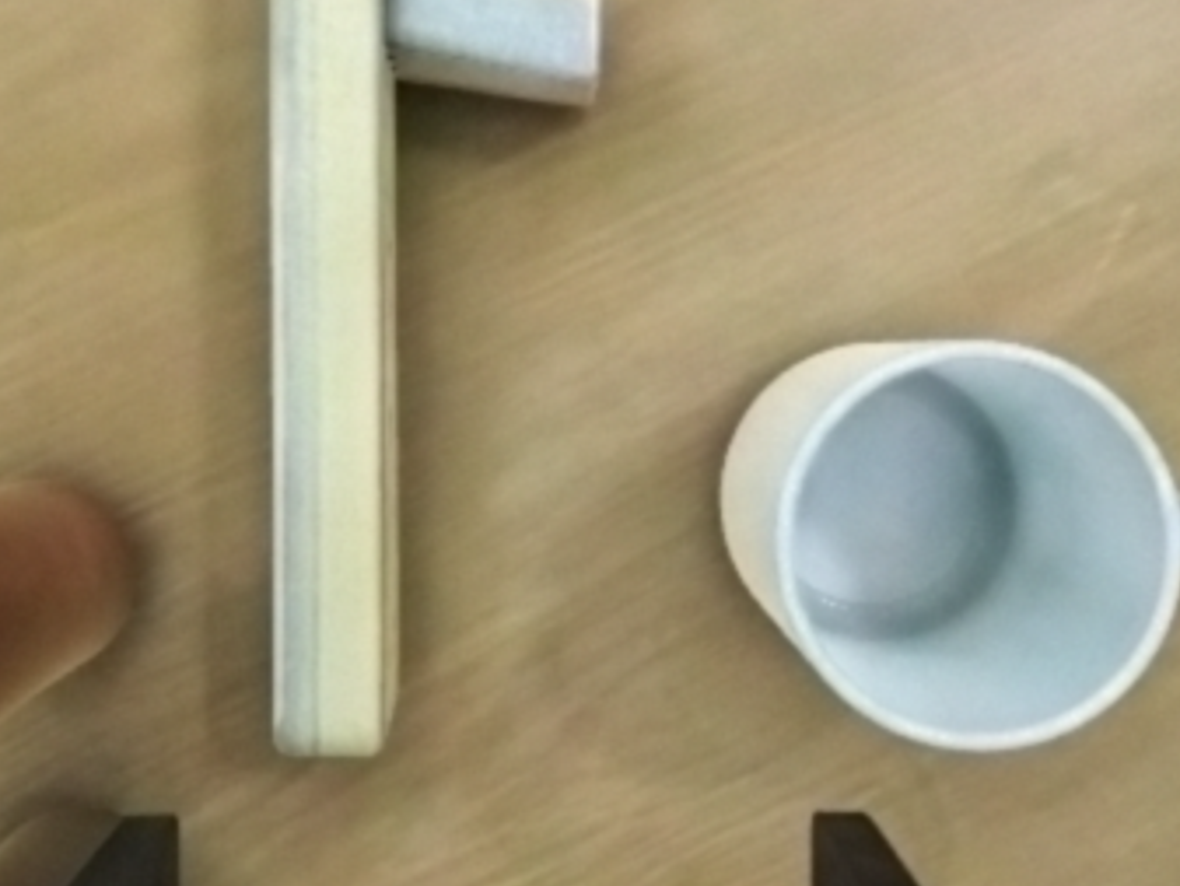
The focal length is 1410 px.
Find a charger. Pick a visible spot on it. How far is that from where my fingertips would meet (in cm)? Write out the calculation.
Where the fingertips would meet: pixel (495, 884), depth: about 16.6 cm
Charger: pixel (537, 19), depth: about 31.6 cm
Forward = object depth - fingertip depth = 31.6 - 16.6 = 15.0 cm
Right of the fingertips: about 0.7 cm
Down from the fingertips: about -13.3 cm
Total distance = sqrt(forward^2 + right^2 + down^2) = sqrt(15.0^2 + 0.7^2 + (-13.3)^2) = 20.1 cm
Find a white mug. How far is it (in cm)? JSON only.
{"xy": [978, 541], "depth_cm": 35.0}
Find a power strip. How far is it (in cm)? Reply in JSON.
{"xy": [323, 439], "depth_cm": 30.6}
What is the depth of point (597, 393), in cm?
35.7
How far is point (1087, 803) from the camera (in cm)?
35.5
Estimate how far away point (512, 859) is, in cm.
35.5
